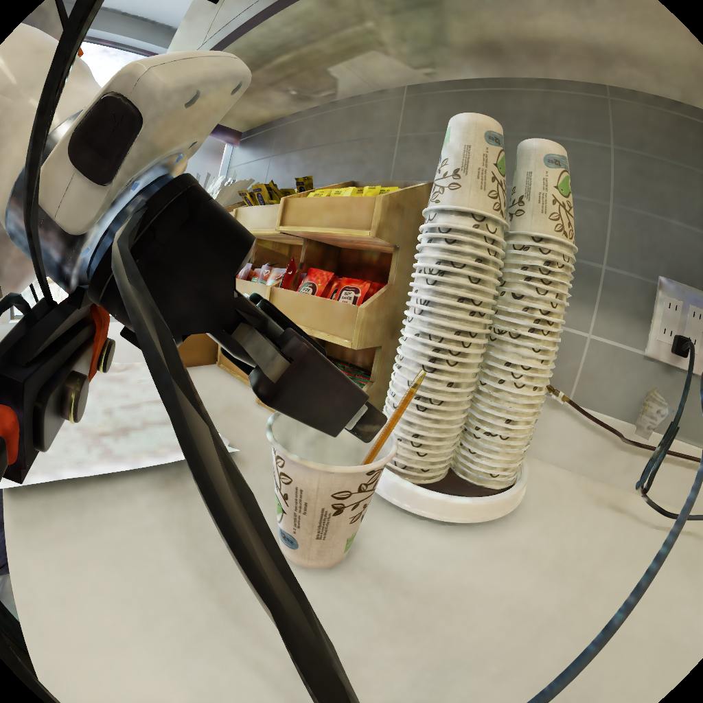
How far is the white round tray near (475, 503) from the surface at (500, 367)? Report lengths in metres. Round it. Reply in plain English.
=> Measured point to point, the white round tray near (475, 503) and the surface at (500, 367) are 0.13m apart.
How far is the surface at (261, 280) from the surface at (627, 208)? Report lengths in metres. Round it. Reply in plain English.
=> Straight-line distance, the surface at (261, 280) to the surface at (627, 208): 0.61m.
Roughly how much farther back than the surface at (98, 198) is the white round tray near (475, 503)? Report lengths in metres. Round it. Reply in plain English.
=> Measured from the camera, the white round tray near (475, 503) sits behind the surface at (98, 198) by 0.19m.
For this image, is the camera closer to the surface at (261, 280) or not, when compared with the surface at (627, 208)?
=> nope
Can you tell me which is farther away, the surface at (592, 324) or the surface at (528, 425)? Reply in plain English.
=> Measured from the camera, the farther of the surface at (592, 324) and the surface at (528, 425) is the surface at (592, 324).
When you look at this photo, can you tell me which of the two, the surface at (246, 44) or the surface at (500, 367), is positioned farther away from the camera that took it? Reply in plain English.
=> Of the surface at (246, 44) and the surface at (500, 367), the camera is farther from the surface at (246, 44).
